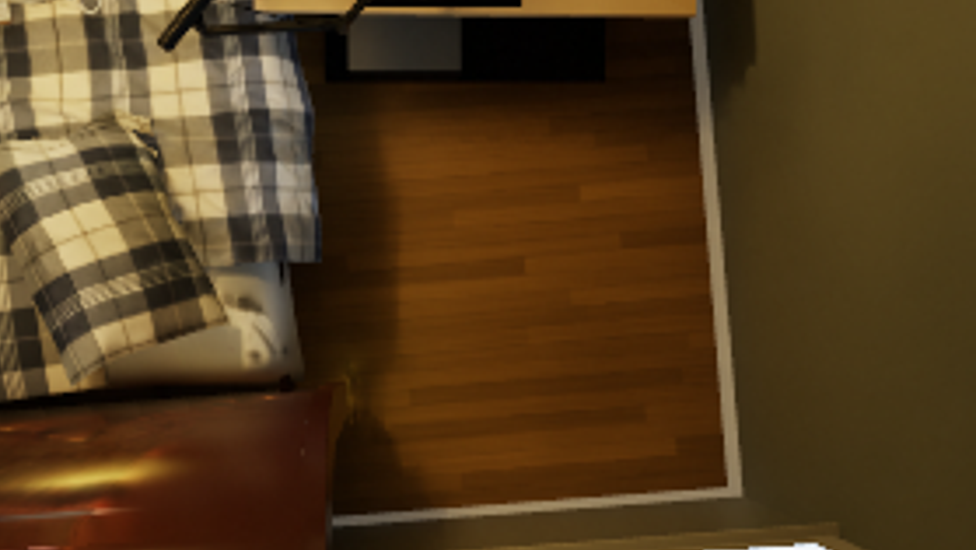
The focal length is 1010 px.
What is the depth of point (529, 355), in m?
3.31
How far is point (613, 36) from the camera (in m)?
3.35
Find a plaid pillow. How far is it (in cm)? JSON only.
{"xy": [71, 264], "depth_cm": 239.9}
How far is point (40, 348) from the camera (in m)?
2.53
